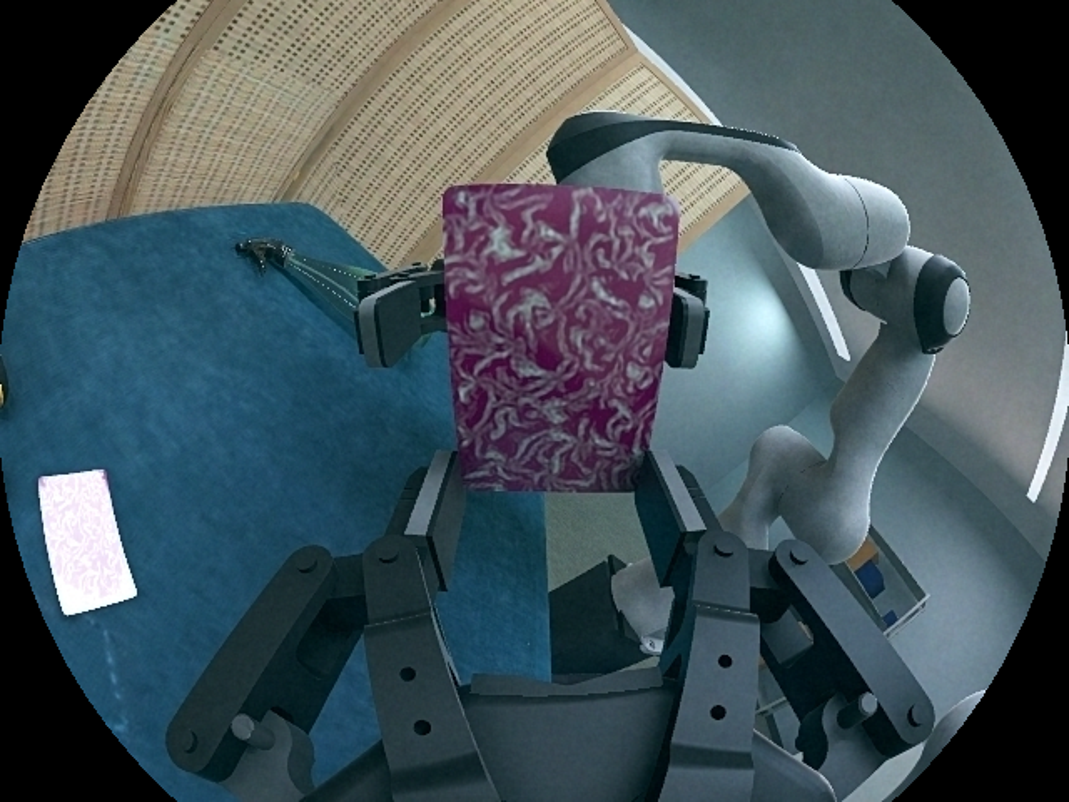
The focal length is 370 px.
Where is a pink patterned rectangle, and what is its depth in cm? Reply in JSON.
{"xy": [542, 269], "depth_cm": 8.5}
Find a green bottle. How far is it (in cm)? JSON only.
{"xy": [338, 278], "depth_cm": 43.6}
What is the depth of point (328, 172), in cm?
79.0
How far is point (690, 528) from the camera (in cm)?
7.6
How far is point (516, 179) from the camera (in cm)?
102.8
